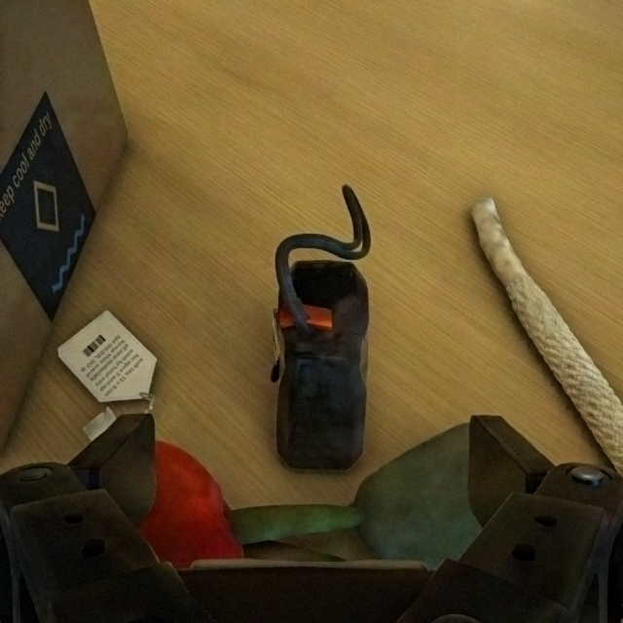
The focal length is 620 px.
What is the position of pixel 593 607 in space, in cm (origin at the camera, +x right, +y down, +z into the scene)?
(3.3, 3.5, 7.3)

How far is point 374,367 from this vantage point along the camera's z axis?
29.0 centimetres

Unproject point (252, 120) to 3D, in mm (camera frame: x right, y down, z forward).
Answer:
(-37, -120, 392)

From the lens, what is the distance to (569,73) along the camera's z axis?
16.51 inches

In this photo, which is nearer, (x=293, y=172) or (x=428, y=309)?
(x=428, y=309)

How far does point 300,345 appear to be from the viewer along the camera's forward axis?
0.708 feet

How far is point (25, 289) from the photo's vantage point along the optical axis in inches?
10.71

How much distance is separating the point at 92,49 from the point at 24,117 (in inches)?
3.12

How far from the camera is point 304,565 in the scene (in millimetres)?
75

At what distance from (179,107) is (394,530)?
0.303m

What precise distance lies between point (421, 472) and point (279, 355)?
6.6 cm

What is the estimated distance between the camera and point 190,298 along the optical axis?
1.028 ft

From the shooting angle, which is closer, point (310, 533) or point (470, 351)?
point (310, 533)

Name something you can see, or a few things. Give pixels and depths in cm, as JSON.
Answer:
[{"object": "white rope", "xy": [519, 284], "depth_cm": 29.9}]

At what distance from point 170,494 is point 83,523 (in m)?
0.128

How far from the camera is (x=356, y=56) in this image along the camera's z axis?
431 millimetres

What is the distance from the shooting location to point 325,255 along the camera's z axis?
32.9 cm
